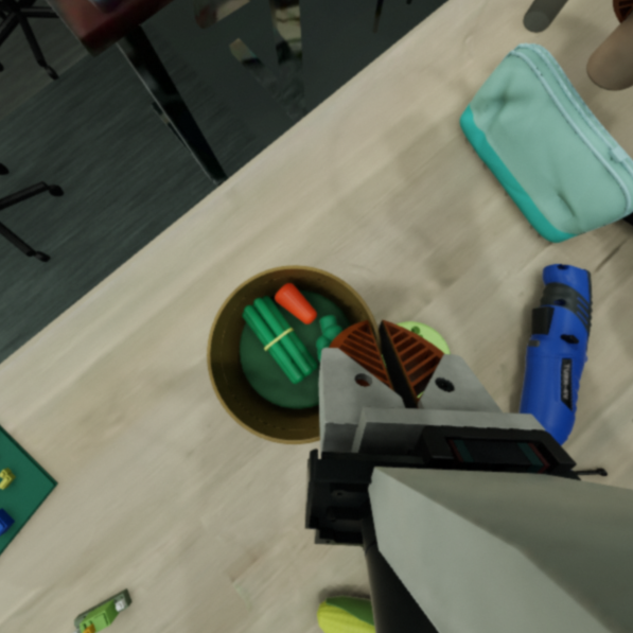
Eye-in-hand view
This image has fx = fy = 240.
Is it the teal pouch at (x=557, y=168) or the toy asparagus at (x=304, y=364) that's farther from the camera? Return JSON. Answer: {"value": "teal pouch"}
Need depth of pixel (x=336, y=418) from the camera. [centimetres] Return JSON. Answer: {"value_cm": 11.2}
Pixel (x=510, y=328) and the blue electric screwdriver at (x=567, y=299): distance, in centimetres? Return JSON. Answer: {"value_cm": 5.9}
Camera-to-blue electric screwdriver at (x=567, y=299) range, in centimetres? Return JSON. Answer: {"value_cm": 27.6}
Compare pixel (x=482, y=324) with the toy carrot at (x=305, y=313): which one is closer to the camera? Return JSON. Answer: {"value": "toy carrot at (x=305, y=313)"}
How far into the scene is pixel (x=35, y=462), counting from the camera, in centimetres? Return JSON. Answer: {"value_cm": 29.7}
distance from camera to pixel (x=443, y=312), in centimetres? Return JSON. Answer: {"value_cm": 31.2}
